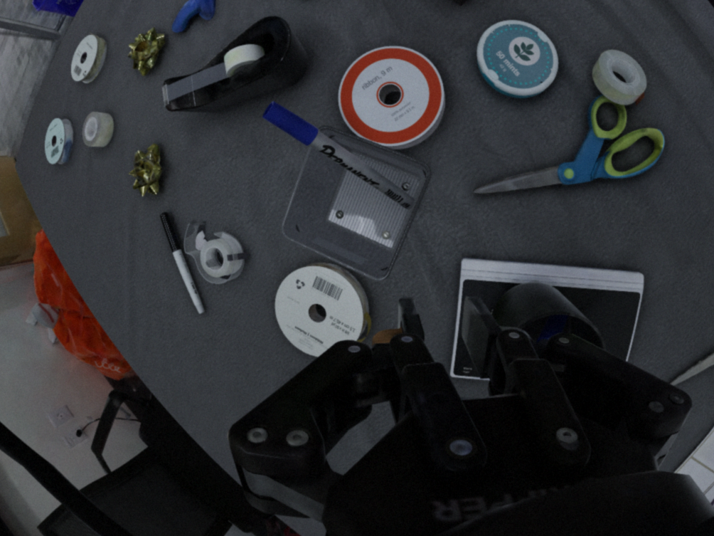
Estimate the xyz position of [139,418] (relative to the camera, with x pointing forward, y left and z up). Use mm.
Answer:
(1515, 1084, -751)

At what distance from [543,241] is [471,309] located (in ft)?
0.707

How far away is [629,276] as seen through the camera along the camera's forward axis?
291 mm

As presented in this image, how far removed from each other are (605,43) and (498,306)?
291 mm

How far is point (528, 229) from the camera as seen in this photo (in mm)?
326

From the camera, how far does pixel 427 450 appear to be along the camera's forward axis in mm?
73

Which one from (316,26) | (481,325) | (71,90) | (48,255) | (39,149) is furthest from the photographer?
(48,255)

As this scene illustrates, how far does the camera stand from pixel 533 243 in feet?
1.071

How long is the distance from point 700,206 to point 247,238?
50.7 cm

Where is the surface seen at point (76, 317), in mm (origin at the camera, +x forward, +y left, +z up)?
(1197, 1147, -203)

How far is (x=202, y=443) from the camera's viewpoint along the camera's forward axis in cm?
50.7

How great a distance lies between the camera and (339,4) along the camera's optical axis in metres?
0.327

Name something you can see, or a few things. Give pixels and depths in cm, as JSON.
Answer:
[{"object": "white ribbon spool", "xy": [329, 289], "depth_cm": 37.0}, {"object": "black tape dispenser", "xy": [222, 90], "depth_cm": 33.2}, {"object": "scissors", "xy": [591, 144], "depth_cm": 28.2}, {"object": "gold bow", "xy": [149, 164], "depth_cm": 40.1}, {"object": "tape roll", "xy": [205, 250], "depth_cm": 40.3}]

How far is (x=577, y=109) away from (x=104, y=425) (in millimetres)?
1176

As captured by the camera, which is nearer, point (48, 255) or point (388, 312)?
point (388, 312)

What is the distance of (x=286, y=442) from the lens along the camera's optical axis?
3.06 inches

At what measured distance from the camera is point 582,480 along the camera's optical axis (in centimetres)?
6.1

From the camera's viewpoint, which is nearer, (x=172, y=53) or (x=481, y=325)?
(x=481, y=325)
